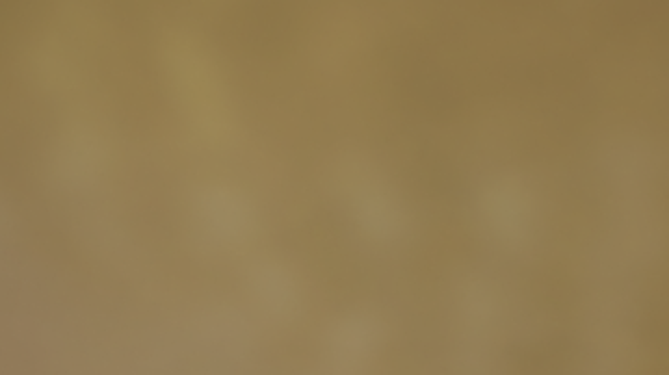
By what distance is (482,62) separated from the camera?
0.127 metres

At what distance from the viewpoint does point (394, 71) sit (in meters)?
0.128

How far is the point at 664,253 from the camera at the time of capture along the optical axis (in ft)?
0.449

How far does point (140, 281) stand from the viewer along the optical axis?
141 mm

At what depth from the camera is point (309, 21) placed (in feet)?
0.414

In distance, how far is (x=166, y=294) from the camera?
142mm

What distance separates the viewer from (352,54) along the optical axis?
0.128 m

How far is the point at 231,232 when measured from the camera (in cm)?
13.8

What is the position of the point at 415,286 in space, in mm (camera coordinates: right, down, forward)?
(8, 10, 140)

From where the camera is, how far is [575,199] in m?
0.134

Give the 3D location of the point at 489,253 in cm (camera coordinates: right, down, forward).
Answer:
(1.5, 0.6, 13.8)

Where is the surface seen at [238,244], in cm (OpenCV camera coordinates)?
(-0.9, 0.5, 13.8)
